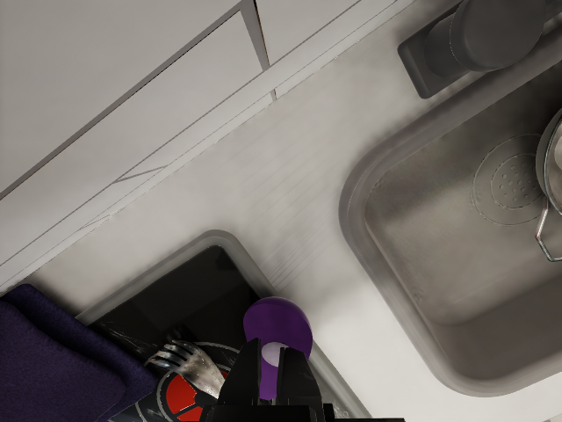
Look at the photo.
Along its own axes, the gripper should go toward the surface at column 179, row 293 by 5 cm left and 2 cm up.
Along its own axes, the gripper should go toward the surface at column 433, row 130 by 8 cm right and 11 cm up.
The separation between the fingertips and the surface at column 435, row 330 measures 14 cm.
